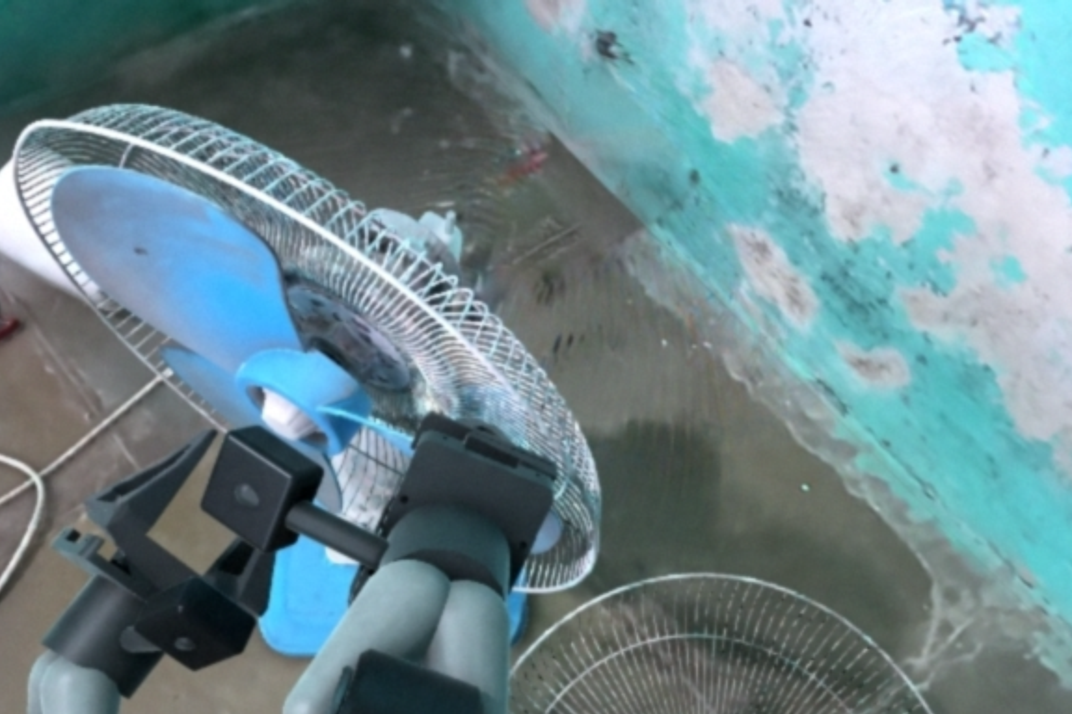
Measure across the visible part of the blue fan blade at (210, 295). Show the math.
Actual span ~ 20.3 cm
Edge pixels: (93, 165), (346, 446)
Span in the image = sqrt((346 - 93)**2 + (446 - 165)**2) = 378 px
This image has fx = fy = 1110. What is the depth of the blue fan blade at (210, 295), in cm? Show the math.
Depth = focal length * actual span / span in the image = 1110 * 20.3 / 378 = 59.6 cm
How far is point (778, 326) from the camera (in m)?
1.143
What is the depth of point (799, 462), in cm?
110.6
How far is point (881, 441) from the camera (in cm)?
111.2
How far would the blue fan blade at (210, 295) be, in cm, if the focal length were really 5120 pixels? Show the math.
Depth = focal length * actual span / span in the image = 5120 * 20.3 / 378 = 275.0 cm
